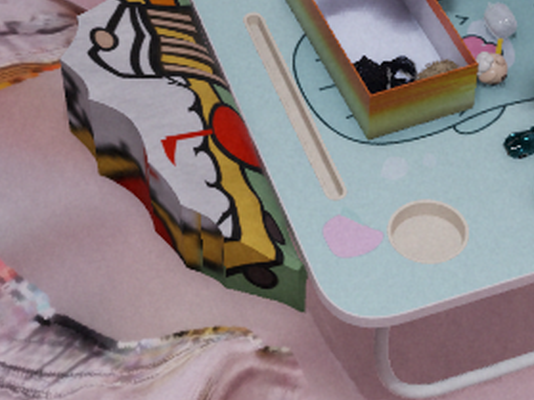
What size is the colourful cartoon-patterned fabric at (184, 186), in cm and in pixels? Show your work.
Physical span ≈ 34.9 cm
Endpoints: (101, 2), (230, 288)
Apparent span = √((230 - 101)² + (288 - 2)²) = 314 px
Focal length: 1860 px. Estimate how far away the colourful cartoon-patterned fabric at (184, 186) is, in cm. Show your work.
Depth = focal length × physical span / apparent span = 1860 × 34.9 / 314 = 206.7 cm
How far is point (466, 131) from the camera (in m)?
1.987
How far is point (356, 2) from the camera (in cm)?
209.1
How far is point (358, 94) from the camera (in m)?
1.949
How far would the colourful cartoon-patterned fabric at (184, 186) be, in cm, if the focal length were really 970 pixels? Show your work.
Depth = focal length × physical span / apparent span = 970 × 34.9 / 314 = 107.8 cm
